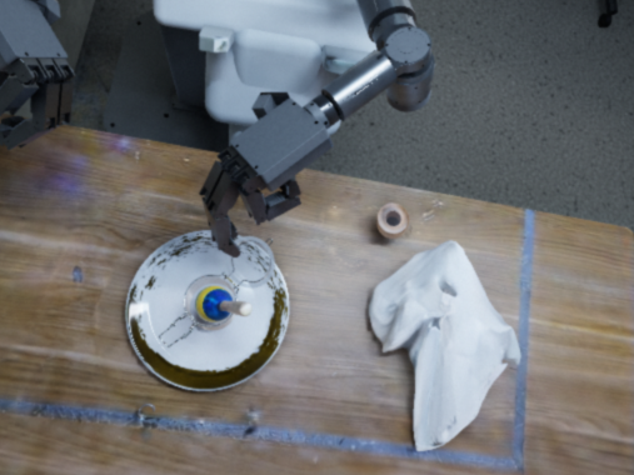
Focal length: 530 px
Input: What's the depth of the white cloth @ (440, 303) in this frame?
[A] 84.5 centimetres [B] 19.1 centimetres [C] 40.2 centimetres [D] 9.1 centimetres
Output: [A]
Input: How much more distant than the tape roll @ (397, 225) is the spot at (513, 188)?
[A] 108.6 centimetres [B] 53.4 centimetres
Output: [A]
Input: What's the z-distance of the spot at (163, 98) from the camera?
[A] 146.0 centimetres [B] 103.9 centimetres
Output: [A]
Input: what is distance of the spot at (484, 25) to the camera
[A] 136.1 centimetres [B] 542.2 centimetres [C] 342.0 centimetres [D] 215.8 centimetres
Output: [D]
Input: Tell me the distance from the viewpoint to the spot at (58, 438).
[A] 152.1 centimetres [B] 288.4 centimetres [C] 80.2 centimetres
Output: [C]
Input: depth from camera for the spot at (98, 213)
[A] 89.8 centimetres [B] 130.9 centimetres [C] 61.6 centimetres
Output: [A]
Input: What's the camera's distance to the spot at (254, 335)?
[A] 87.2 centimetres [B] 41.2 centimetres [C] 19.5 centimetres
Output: [A]
